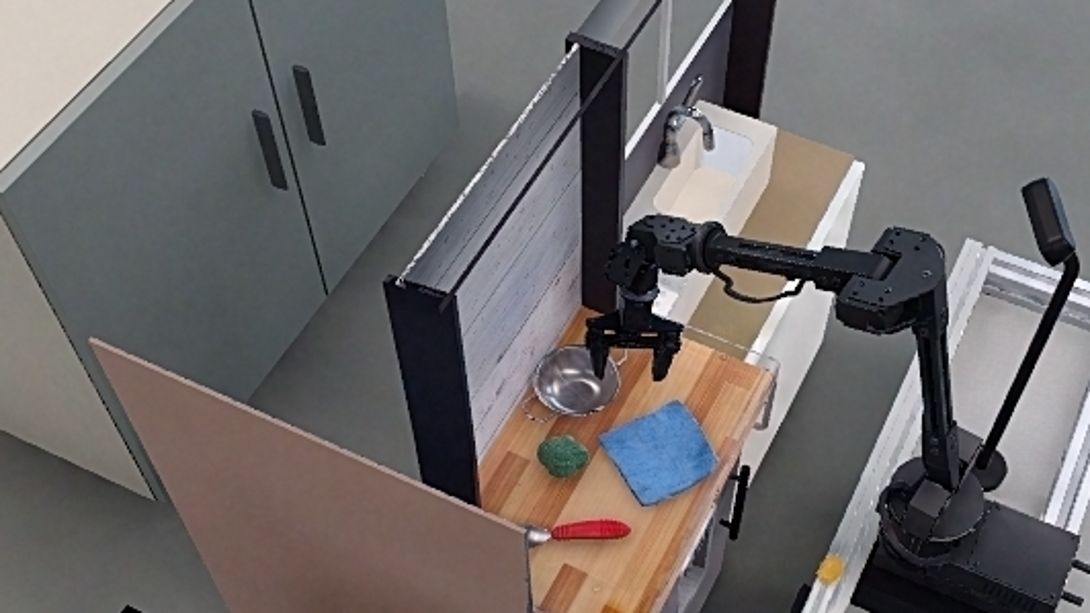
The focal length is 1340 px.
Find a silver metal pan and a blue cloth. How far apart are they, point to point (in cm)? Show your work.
Silver metal pan: at (560, 368), depth ≈ 154.3 cm
Blue cloth: at (675, 462), depth ≈ 148.1 cm
Difference across the image ≈ 16.9 cm
Depth difference = 154.3 - 148.1 = 6.2 cm
Total distance = √(difference across the image² + depth difference²) = √(16.9² + 6.2²) = 18.0 cm
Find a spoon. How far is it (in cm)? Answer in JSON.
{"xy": [587, 532], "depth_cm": 142.4}
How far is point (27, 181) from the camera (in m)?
1.465
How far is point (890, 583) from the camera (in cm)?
141.1
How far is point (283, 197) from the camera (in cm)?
196.5
